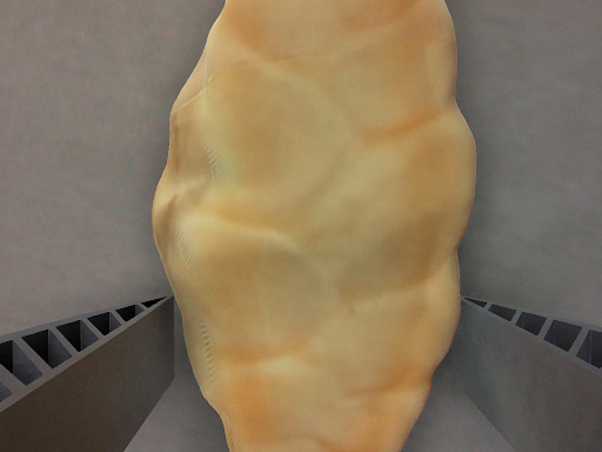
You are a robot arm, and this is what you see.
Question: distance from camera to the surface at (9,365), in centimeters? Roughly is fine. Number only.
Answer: 7

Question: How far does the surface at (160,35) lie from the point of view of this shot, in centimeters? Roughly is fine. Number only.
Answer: 12

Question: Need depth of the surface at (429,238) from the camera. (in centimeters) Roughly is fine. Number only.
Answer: 9

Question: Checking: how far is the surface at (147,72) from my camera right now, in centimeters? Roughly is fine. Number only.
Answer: 12

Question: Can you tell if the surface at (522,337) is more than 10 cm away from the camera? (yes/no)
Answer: no

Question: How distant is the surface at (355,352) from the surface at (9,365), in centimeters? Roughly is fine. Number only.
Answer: 7

